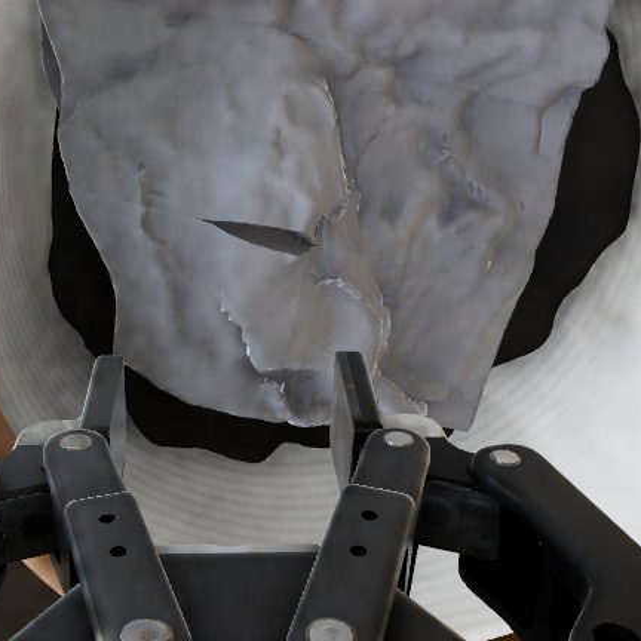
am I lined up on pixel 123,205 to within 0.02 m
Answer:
Nope.
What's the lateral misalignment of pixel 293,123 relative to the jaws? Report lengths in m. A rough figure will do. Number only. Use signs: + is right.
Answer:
0.03
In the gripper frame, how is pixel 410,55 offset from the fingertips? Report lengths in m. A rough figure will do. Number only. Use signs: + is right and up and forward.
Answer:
(0.08, 0.05, 0.21)
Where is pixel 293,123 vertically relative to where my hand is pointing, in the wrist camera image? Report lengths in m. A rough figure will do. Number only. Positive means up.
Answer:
0.03
